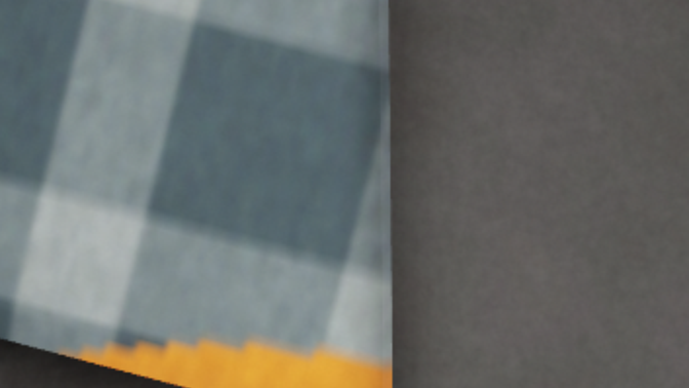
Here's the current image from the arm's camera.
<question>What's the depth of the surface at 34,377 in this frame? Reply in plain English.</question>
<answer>It's about 0.205 m away.</answer>
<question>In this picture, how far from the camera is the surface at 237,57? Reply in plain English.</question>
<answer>Roughly 0.192 m from the viewpoint.</answer>
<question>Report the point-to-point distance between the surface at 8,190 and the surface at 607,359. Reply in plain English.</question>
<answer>Straight line: 0.085 m.</answer>
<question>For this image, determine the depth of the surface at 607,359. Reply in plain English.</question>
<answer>The surface at 607,359 sits about 0.212 m away.</answer>
